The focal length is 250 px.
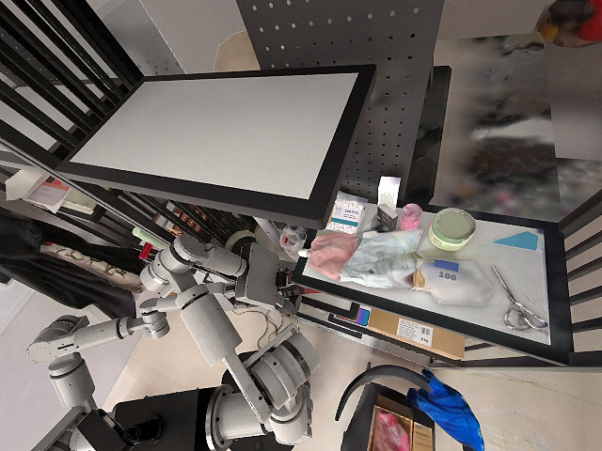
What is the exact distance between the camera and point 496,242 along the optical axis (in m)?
0.56

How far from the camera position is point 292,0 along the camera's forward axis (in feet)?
1.18

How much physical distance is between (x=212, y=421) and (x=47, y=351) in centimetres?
57.1

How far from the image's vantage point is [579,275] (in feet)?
1.55

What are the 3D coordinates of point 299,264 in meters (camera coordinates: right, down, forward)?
(-0.004, 0.103, 0.648)

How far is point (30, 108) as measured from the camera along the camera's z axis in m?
0.44

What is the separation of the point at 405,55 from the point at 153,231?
28.04 inches

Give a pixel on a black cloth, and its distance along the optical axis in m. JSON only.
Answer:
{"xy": [54, 236], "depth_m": 1.166}

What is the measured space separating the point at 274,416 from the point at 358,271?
363 mm

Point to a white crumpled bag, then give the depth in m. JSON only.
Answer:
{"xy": [375, 254], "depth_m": 0.603}

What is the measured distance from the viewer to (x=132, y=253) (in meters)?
1.52

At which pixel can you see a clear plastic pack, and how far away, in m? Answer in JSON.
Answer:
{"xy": [456, 277], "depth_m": 0.521}

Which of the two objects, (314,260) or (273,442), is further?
(273,442)

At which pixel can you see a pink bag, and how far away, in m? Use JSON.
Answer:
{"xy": [334, 252], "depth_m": 0.627}

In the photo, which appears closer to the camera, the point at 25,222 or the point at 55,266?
the point at 25,222

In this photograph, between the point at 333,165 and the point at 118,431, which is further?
the point at 118,431

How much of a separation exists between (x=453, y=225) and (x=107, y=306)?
1803 millimetres

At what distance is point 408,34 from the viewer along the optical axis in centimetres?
34.7

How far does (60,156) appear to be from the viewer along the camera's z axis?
0.52 m

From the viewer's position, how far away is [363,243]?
0.63 m

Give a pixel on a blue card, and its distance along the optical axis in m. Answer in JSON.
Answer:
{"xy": [528, 237], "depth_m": 0.545}

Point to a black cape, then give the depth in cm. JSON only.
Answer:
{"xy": [21, 257], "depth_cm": 108.0}

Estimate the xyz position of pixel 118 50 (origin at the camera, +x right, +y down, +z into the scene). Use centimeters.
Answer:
(-39.7, -38.1, 53.3)
